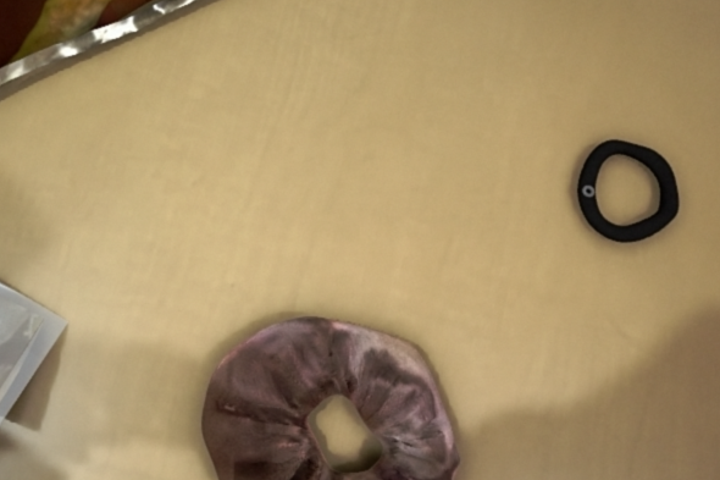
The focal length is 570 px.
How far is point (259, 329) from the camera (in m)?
0.261
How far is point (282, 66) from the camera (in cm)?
29.7
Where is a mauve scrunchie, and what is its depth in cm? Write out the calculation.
Location: (313, 352)
Edges: (216, 472), (439, 393)
Apparent size = sqrt((439 - 216)^2 + (472 - 393)^2) = 237 px
Physical size ≈ 10.0 cm
Depth = focal length * physical size / apparent size = 570 * 10.0 / 237 = 24.1 cm
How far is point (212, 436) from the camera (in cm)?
23.3
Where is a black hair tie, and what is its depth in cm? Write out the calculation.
Location: (588, 199)
Edges: (578, 179), (678, 207)
Apparent size = sqrt((678 - 578)^2 + (207 - 179)^2) = 104 px
Physical size ≈ 4.9 cm
Depth = focal length * physical size / apparent size = 570 * 4.9 / 104 = 26.9 cm
